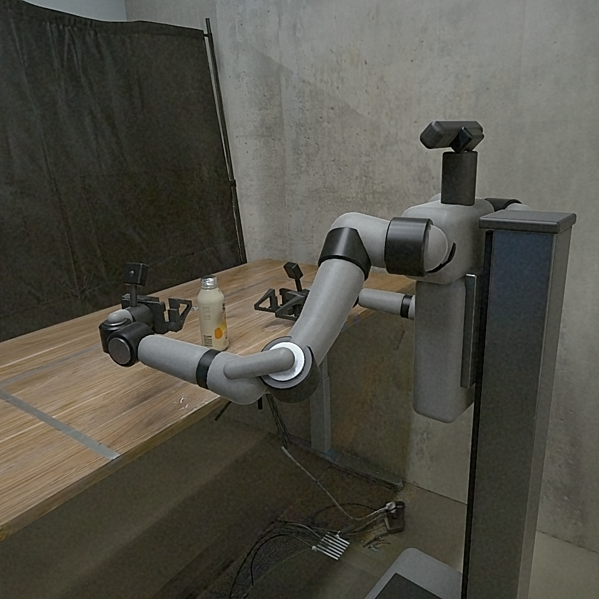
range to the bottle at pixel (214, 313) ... 1.21 m
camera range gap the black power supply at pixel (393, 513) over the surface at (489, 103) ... 0.34 m
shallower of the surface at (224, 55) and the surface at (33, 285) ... the surface at (33, 285)
